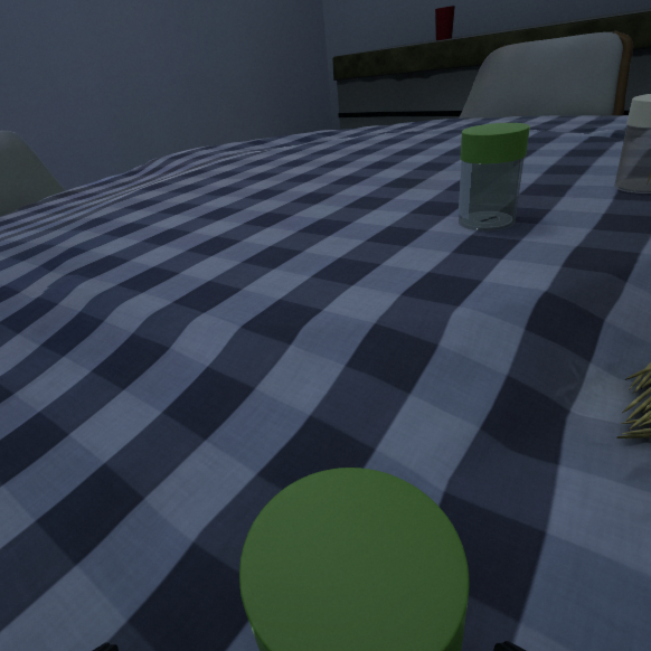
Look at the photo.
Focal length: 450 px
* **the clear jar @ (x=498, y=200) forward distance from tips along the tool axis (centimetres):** 31.1
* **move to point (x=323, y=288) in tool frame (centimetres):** right 2.0 / up 1.0 / forward 25.2
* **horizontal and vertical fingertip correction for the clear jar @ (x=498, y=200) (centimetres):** right 16.5 / up 6.7
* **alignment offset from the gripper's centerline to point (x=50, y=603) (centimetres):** left 10.1 / down 6.6
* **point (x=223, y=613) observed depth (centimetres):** 17.1
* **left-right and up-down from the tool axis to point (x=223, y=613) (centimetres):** left 2.9 / down 6.0
